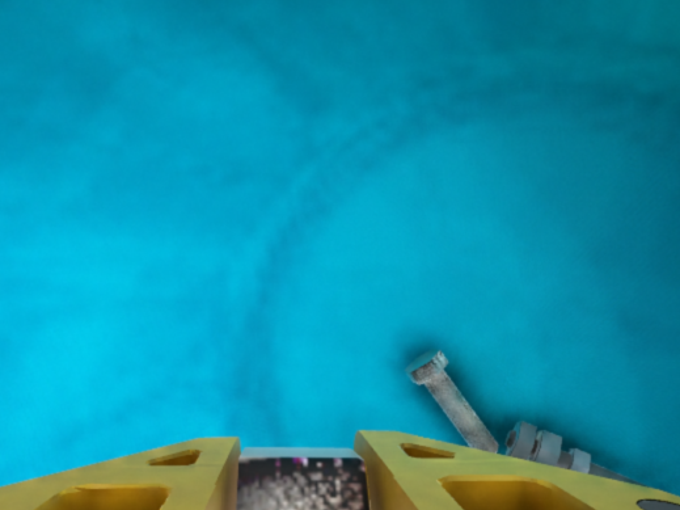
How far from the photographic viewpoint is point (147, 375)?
18.2cm

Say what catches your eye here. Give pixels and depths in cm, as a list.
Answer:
- bolt (421,372): 18.9 cm

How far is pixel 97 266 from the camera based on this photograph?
6.04 inches

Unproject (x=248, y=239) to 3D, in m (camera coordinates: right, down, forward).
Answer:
(-0.034, -0.006, 0.202)

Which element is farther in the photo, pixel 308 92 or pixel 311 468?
pixel 308 92

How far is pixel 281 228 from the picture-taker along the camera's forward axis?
0.207m

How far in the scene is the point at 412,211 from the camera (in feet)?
0.644

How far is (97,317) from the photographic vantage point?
160mm

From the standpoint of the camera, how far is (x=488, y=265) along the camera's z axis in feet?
0.628

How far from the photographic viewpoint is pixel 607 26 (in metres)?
0.153

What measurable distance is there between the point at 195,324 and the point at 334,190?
71mm

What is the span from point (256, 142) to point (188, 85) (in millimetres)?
38

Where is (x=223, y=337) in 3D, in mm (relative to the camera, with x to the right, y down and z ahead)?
(-46, 32, 210)

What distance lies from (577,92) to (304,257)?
104mm

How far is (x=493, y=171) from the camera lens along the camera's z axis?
0.613ft

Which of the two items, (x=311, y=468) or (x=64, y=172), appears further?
(x=64, y=172)

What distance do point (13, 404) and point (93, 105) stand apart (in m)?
0.085

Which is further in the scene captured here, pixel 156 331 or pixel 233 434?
pixel 233 434
